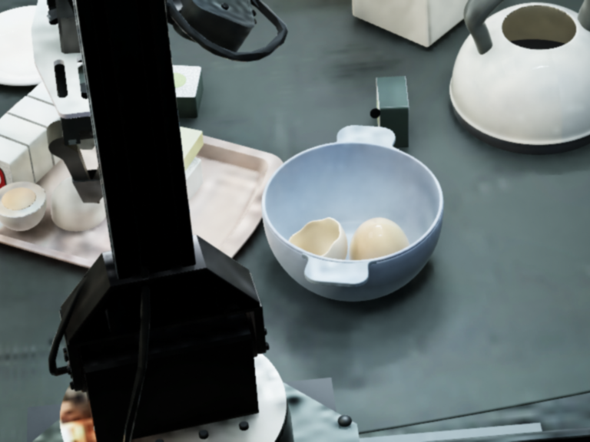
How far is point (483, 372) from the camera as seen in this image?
120.3cm

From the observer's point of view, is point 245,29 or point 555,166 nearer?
point 245,29

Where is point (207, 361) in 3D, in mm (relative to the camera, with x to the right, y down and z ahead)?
(-46, 73, 995)

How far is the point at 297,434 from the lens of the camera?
1116 mm

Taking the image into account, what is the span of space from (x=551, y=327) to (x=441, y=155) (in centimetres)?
18.6

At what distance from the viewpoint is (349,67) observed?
144.3 cm

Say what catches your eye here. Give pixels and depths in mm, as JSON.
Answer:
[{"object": "white kettle", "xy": [536, 87], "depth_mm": 1330}, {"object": "white sushi slice", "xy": [28, 135], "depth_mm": 1337}]

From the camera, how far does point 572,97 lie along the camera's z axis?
1.333 meters

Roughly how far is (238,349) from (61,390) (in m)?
0.246

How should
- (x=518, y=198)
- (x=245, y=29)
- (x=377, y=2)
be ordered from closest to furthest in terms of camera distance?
(x=245, y=29) → (x=518, y=198) → (x=377, y=2)

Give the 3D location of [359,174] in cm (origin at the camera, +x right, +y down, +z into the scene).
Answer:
(4.4, -3.2, 130.5)

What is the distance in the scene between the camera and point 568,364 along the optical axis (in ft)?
3.954

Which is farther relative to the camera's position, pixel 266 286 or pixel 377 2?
pixel 377 2

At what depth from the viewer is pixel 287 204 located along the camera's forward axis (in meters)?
1.290

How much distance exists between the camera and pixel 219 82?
1.436 m

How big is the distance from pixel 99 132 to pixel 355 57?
57.5 cm

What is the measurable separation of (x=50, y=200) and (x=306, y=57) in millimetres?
240

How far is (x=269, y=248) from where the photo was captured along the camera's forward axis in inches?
51.08
